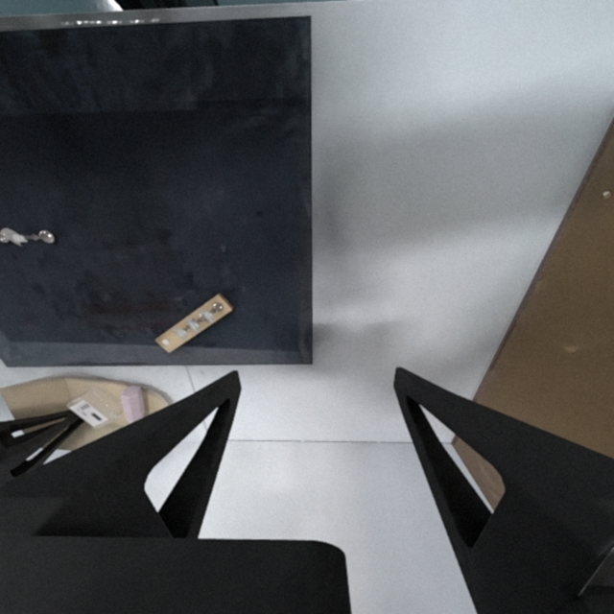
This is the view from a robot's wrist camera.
Q1. Which one is farther, camera-wise: the clear plastic box at (x=95, y=406) or point (x=148, y=293)? Return JSON.
A1. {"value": "clear plastic box at (x=95, y=406)"}

Q2. Which one is farther, camera-wise: point (x=462, y=519) or point (x=123, y=348)? Return JSON.
A2. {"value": "point (x=123, y=348)"}

Q3. Which one is farther, camera-wise: point (x=31, y=288) or point (x=65, y=113)? Return JSON.
A3. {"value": "point (x=31, y=288)"}

Q4. Which one is farther, camera-wise: point (x=129, y=325) or point (x=242, y=212)? Return JSON.
A4. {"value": "point (x=129, y=325)"}

Q5. How far does point (x=123, y=348) sit from the clear plastic box at (x=95, y=406)? Measure in millimeters. Return JSON.
A5. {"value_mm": 100}

Q6. Point (x=148, y=293) is how far from point (x=462, y=519)? Measure in millimeters. Return JSON.
A6. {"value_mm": 312}

Q7. Work out how far point (x=129, y=325) is from point (x=31, y=288). Measure in millimeters. Return JSON.
A7. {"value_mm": 115}

